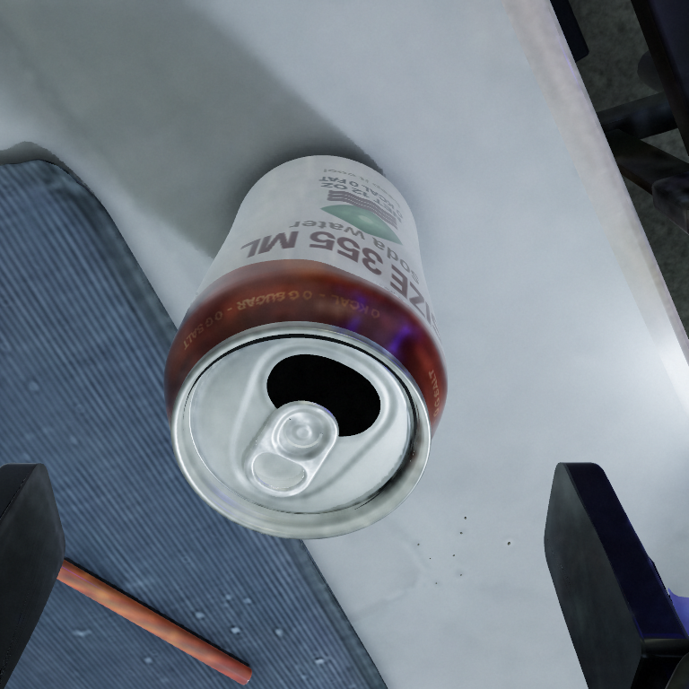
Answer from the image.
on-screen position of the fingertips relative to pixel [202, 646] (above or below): above
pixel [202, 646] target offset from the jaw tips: 0.064 m left, 0.217 m down and 0.124 m forward
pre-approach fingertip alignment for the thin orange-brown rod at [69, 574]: 0.121 m left and 0.166 m down
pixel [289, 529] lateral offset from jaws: 0.005 m left
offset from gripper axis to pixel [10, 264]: 0.116 m left and 0.014 m down
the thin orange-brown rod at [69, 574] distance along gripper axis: 0.123 m
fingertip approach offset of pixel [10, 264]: 0.132 m
